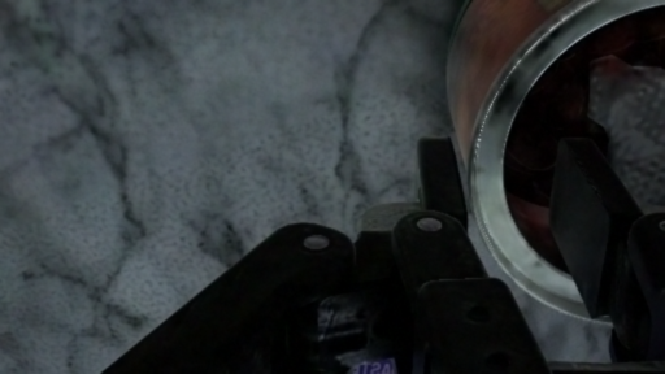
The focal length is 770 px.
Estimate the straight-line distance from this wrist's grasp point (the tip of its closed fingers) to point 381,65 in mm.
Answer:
73

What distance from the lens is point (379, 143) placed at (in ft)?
0.792

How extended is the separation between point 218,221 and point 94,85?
59 millimetres

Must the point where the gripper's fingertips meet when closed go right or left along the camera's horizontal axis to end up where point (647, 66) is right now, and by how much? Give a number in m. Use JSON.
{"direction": "right", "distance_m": 0.043}

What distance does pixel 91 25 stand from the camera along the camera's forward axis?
227mm

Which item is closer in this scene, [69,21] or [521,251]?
[521,251]

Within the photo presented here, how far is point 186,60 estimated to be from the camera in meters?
0.231

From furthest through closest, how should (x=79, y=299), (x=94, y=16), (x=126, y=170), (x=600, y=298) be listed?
1. (x=79, y=299)
2. (x=126, y=170)
3. (x=94, y=16)
4. (x=600, y=298)

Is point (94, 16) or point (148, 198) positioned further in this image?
point (148, 198)

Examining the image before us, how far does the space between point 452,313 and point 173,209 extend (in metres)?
0.173

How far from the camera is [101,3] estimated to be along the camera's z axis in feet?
0.735

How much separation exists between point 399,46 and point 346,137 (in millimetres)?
33

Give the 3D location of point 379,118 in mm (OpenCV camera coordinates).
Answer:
(15, -21, 238)

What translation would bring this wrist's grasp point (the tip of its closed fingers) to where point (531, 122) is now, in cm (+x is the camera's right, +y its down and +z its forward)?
(1.9, -1.5, 4.3)

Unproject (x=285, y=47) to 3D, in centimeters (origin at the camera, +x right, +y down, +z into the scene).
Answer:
(-1.4, -4.1, 22.8)

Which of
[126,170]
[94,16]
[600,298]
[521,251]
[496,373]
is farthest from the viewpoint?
[126,170]

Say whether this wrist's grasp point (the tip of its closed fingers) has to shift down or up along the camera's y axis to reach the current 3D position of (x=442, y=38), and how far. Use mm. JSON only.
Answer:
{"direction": "up", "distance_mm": 41}

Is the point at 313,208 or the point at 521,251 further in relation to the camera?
the point at 313,208

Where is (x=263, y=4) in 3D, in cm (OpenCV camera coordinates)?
(-2.0, -5.3, 22.3)

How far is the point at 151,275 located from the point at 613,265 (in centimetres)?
17.4

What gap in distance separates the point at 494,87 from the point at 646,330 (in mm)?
58

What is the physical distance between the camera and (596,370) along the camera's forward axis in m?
0.098

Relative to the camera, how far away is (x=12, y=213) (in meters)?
0.258

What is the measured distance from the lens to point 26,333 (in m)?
0.280

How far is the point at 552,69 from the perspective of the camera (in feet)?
0.665

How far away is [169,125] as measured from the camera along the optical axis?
241 mm

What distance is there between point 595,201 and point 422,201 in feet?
0.101
